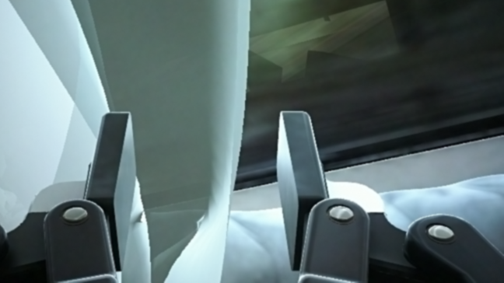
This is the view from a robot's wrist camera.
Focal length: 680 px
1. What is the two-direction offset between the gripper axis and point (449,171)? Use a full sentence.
To line the gripper up with point (449,171) in its own frame, it should move 19.6 cm to the right and 23.0 cm down.
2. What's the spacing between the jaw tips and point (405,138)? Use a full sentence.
The Euclidean distance from the gripper fingertips to point (405,138) is 43.3 cm.
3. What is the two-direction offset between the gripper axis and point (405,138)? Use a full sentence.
To center point (405,138) on the tool axis, the gripper moves 17.0 cm to the right and 22.4 cm down.
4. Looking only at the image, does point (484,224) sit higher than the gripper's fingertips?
No.
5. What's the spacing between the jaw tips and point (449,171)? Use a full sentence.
The Euclidean distance from the gripper fingertips to point (449,171) is 41.9 cm.
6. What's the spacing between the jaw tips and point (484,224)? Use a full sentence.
The Euclidean distance from the gripper fingertips to point (484,224) is 34.1 cm.
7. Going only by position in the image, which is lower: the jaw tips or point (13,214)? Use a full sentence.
In the image, point (13,214) appears lower than the jaw tips.
